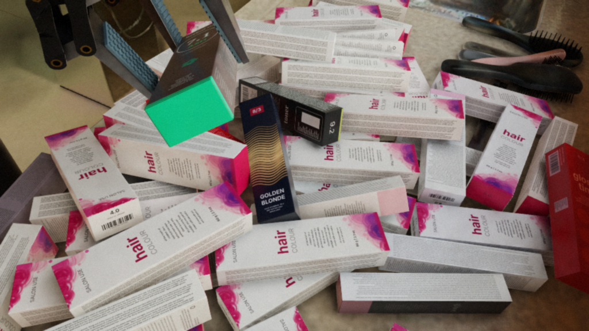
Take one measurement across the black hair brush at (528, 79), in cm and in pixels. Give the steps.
Physical size ≈ 20.9 cm
Edge pixels: (441, 69), (583, 86)
Size in the image = √((583 − 441)² + (86 − 69)²) = 143 px
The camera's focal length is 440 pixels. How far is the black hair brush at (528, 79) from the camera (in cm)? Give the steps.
Distance from the camera = focal length × physical size / size in the image = 440 × 20.9 / 143 = 64.3 cm
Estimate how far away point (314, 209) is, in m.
0.45
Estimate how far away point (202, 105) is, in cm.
25.6
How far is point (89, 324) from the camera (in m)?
0.34
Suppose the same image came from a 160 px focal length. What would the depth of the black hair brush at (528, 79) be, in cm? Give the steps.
Distance from the camera = focal length × physical size / size in the image = 160 × 20.9 / 143 = 23.4 cm
